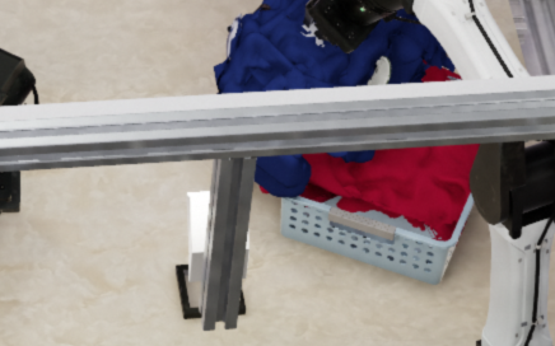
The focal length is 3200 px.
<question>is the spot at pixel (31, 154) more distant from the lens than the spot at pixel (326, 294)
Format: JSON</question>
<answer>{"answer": false}</answer>
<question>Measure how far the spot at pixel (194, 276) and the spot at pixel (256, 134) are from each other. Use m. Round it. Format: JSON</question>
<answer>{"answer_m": 0.2}</answer>
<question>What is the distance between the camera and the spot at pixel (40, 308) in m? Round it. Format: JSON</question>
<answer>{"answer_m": 3.6}</answer>
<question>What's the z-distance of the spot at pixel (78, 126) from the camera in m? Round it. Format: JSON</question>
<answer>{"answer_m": 2.6}</answer>
